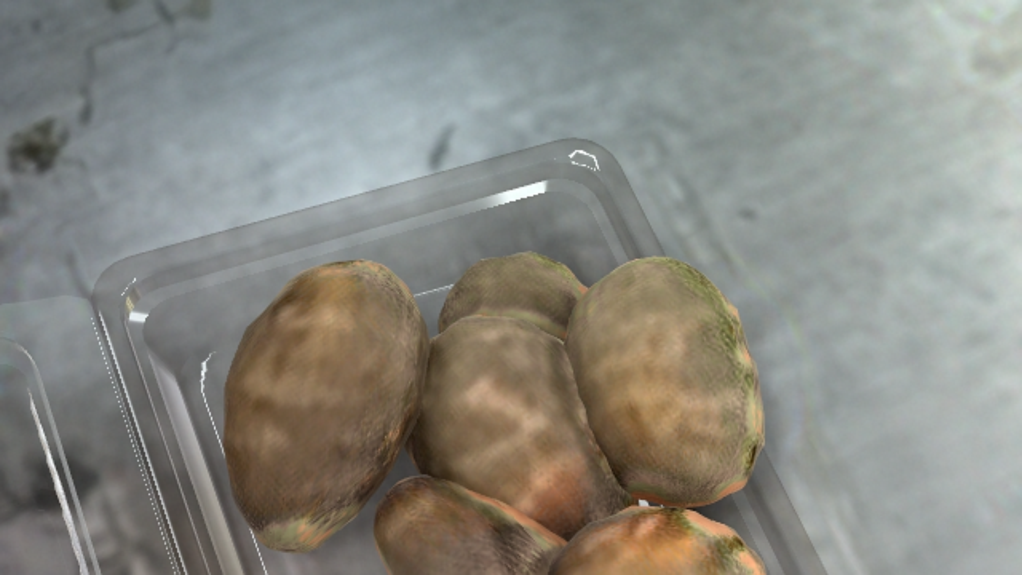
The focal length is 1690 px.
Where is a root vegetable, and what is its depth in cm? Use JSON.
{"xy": [497, 392], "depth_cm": 33.0}
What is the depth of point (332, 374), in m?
0.319
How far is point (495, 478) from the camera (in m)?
0.329
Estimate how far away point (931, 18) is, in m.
0.400
